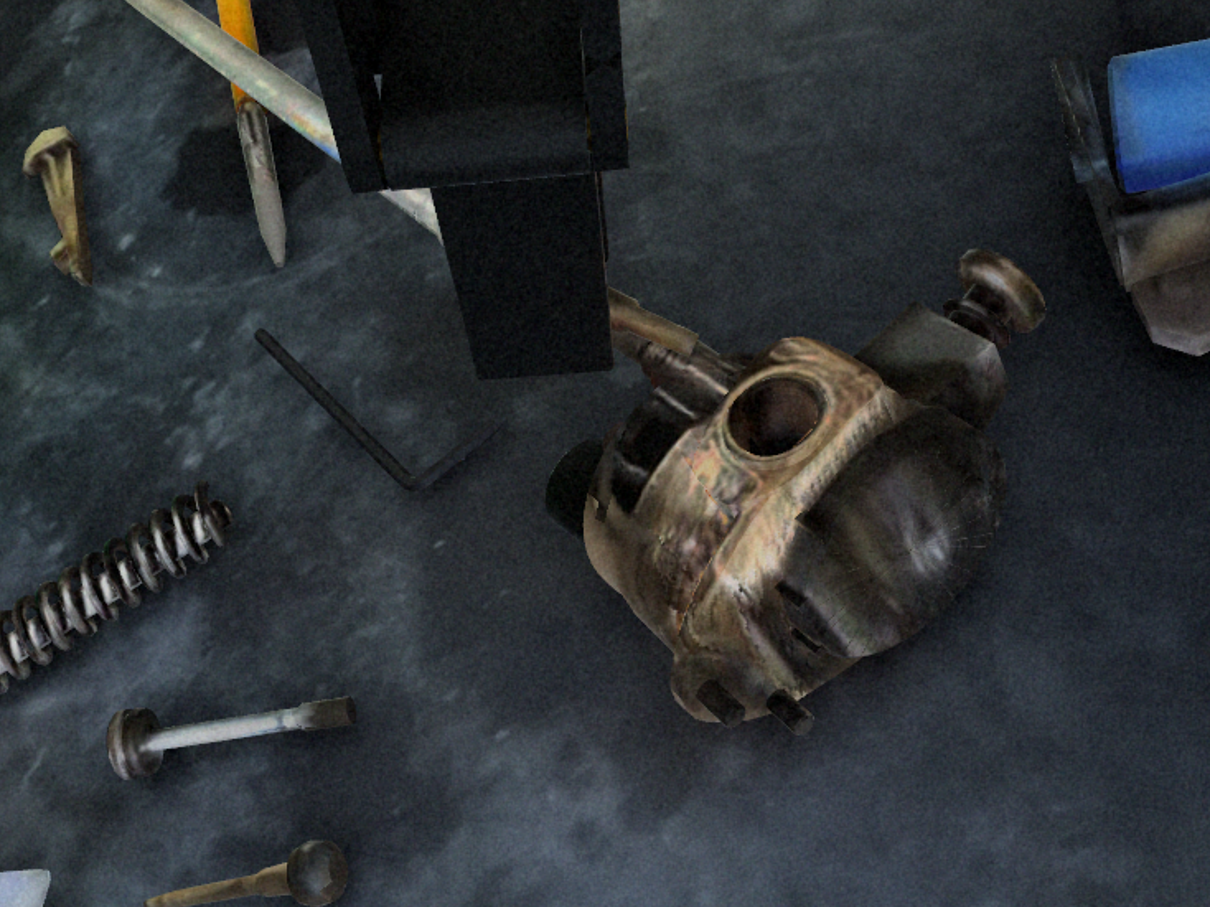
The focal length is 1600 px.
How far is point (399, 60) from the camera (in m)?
0.19
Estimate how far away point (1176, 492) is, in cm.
29.5
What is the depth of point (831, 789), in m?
0.29
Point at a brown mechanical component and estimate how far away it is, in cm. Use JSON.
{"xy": [719, 477], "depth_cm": 26.8}
